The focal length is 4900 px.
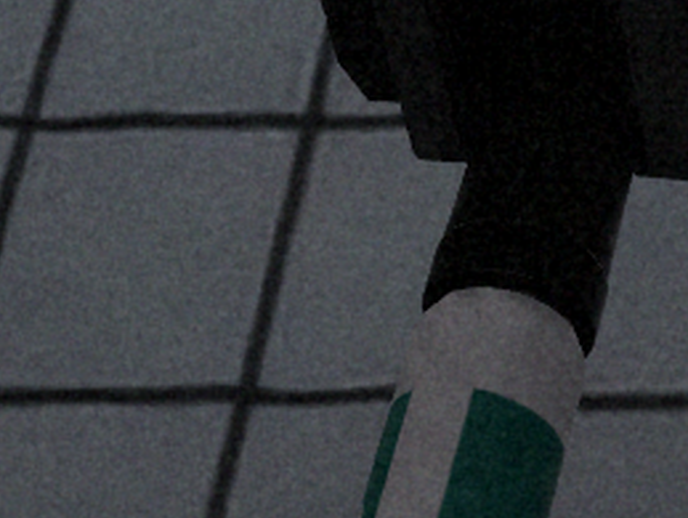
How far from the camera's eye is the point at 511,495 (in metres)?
0.425

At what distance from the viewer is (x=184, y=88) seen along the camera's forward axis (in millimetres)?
643

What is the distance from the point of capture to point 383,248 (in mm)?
616

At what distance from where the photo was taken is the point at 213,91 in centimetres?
64.2

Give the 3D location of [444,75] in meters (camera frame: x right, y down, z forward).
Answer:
(0.009, -0.017, 0.447)

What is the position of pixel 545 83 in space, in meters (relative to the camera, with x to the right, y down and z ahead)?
(0.018, -0.016, 0.449)

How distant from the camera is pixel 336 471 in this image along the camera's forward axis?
59.1cm

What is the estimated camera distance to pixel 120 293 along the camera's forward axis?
619 mm

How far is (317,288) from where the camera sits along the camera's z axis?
24.13 inches

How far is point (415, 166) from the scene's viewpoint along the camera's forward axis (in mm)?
625

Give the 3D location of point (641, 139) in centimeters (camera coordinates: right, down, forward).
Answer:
(2.7, -1.1, 44.7)

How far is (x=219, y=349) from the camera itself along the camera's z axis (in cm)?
60.9

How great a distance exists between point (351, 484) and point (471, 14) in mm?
149

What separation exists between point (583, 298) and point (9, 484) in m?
0.174
